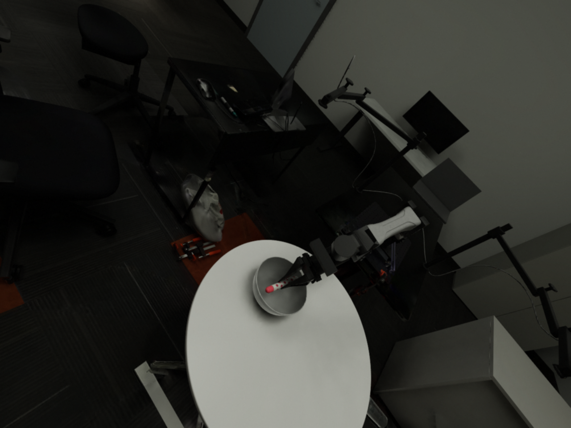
camera to the dark keyboard @ (245, 110) distance pls
Report lengths in centimetres. Use a full sentence. Answer: The range from the camera to the dark keyboard @ (245, 110) is 118.6 centimeters.
I want to know how far the office chair @ (64, 170) is from the camera. Report lengths in centimetres. Use a full sentence. Answer: Seen from the camera, the office chair @ (64, 170) lies at a depth of 90.4 centimeters.
How far is pixel (267, 370) from me, looking through this camera, in centimetres? Use a full sentence. Answer: The camera sees pixel (267, 370) at a depth of 63.1 centimeters.
Report the point-to-point distance between the screw clamps @ (192, 256) and the shopping bag @ (209, 216). Report lengths in centimetres. Use a full sentence. Answer: The screw clamps @ (192, 256) and the shopping bag @ (209, 216) are 24.9 centimeters apart.
